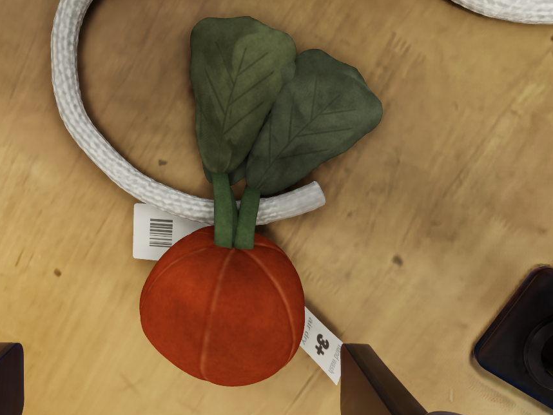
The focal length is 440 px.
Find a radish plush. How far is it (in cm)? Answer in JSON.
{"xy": [219, 318], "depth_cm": 18.4}
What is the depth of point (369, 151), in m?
0.24
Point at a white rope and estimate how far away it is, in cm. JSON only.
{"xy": [181, 204], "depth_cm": 23.3}
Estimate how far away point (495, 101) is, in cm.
22.8
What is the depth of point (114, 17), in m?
0.23
